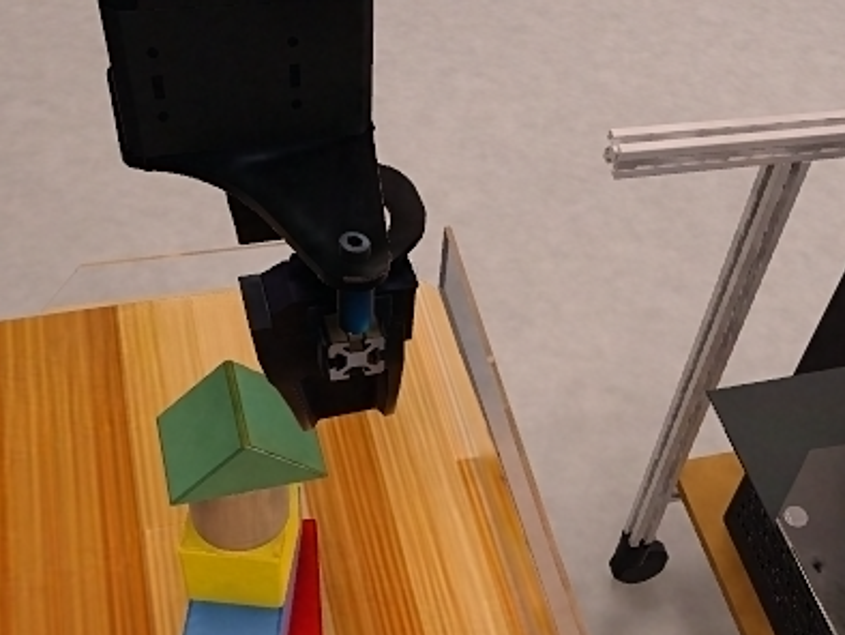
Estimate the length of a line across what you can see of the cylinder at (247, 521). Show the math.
Real size ≈ 2.6 cm
Opposite edges: (195, 531), (289, 513)
Size in pixels = √((289 - 195)² + (531 - 513)²) = 96 px
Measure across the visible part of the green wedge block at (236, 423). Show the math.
Real size ≈ 3.5 cm
Opposite edges: (224, 360), (249, 490)
Size in pixels = √((249 - 224)² + (490 - 360)²) = 132 px
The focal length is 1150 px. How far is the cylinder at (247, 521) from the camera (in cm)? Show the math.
Depth = focal length · real size / size in pixels = 1150 · 2.6 / 96 = 31.1 cm
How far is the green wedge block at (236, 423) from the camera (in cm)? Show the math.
Depth = focal length · real size / size in pixels = 1150 · 3.5 / 132 = 30.5 cm
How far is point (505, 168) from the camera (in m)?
1.399
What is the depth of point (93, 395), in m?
0.458
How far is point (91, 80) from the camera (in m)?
1.382
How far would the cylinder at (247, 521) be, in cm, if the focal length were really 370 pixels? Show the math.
Depth = focal length · real size / size in pixels = 370 · 2.6 / 96 = 10.0 cm
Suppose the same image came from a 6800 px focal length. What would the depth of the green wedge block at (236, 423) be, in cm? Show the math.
Depth = focal length · real size / size in pixels = 6800 · 3.5 / 132 = 180.3 cm
